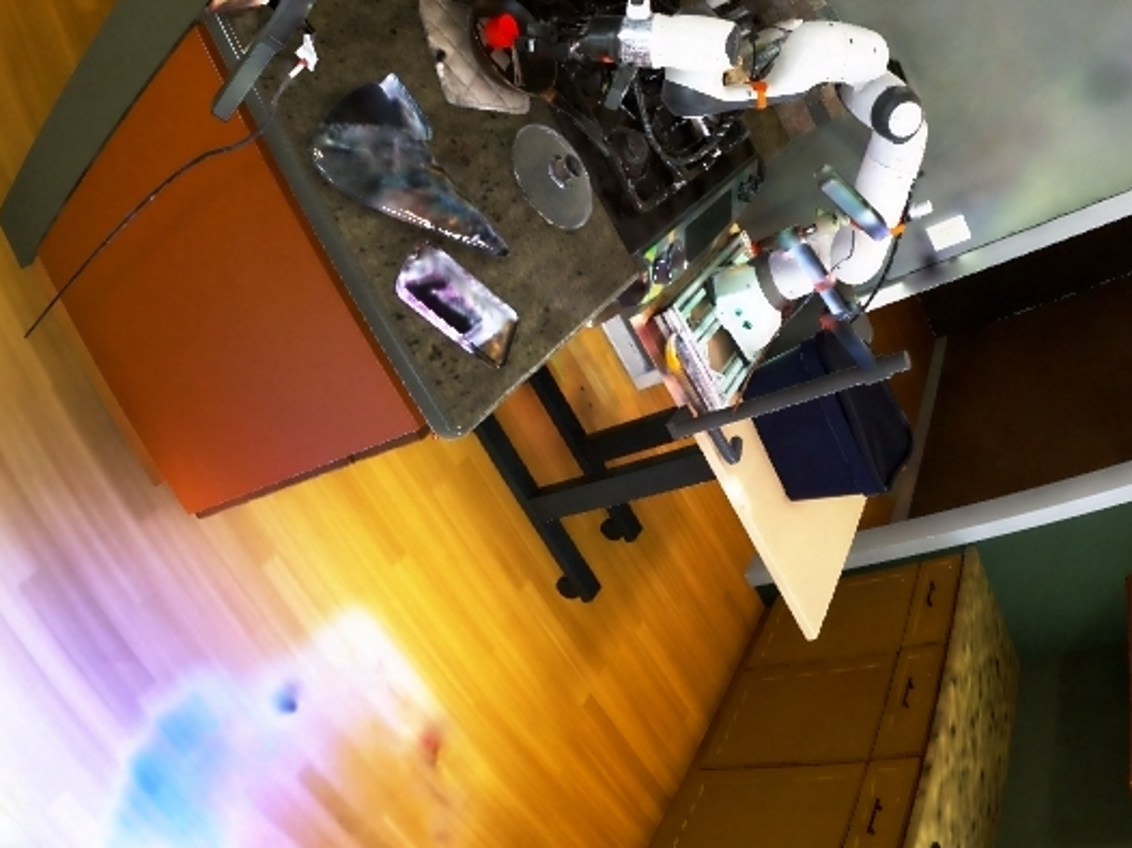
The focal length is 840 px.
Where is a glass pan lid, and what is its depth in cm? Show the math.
Location: (552, 156)
Endpoints: (525, 125), (578, 229)
Apparent size = √((578 - 525)² + (229 - 125)²) = 117 px
True size ≈ 19.4 cm
Distance from the camera = focal length × true size / apparent size = 840 × 19.4 / 117 = 139.3 cm
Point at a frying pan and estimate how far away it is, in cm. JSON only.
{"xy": [539, 78], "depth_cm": 139.9}
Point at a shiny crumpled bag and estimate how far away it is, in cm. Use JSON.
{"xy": [386, 179], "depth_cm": 104.1}
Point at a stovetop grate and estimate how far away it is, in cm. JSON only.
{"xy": [681, 181], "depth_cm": 163.7}
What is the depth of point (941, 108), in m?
2.179
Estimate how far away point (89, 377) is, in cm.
146.8
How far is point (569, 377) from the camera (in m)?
2.715
